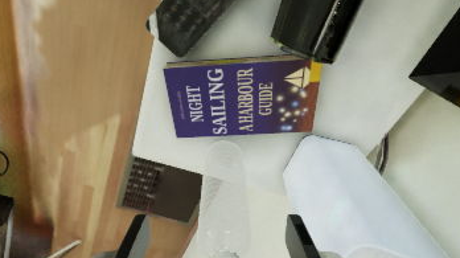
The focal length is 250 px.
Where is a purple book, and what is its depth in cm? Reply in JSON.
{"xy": [272, 105], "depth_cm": 32.2}
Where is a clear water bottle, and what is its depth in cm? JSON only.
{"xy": [229, 207], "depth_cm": 26.7}
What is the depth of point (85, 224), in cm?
150.4
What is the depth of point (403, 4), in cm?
27.8
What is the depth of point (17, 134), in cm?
114.7
